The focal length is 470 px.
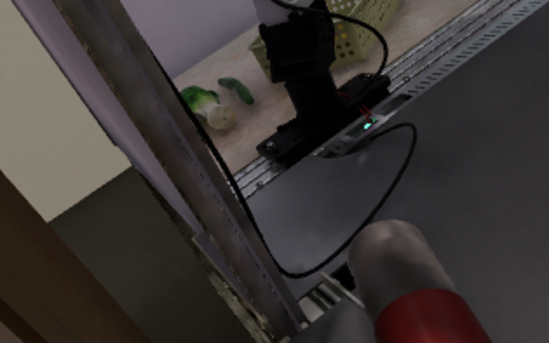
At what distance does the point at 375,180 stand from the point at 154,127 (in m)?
0.294

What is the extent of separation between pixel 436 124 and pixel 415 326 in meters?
0.337

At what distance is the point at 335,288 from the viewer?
412mm

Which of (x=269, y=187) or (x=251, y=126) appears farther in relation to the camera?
(x=251, y=126)

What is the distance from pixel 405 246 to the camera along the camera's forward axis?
338 millimetres

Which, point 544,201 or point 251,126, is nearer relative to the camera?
point 544,201

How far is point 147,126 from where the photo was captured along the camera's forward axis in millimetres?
293

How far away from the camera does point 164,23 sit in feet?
4.330

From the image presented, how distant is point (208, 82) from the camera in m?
1.138

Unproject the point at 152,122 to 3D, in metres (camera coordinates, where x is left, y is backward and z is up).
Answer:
(0.078, -0.294, 0.030)

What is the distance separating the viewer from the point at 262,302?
37.3 centimetres

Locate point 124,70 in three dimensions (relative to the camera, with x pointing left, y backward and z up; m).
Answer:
(0.090, -0.279, 0.060)

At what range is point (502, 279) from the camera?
0.355 m

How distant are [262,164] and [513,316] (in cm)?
40.8

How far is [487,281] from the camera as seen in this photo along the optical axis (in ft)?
1.176

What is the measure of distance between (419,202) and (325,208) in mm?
100

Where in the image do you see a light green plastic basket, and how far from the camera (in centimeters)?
(386, 6), 90.9 centimeters

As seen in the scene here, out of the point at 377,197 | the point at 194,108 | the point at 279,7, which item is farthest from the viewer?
the point at 194,108

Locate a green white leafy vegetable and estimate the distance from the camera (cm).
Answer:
[206,98], 90.7 cm
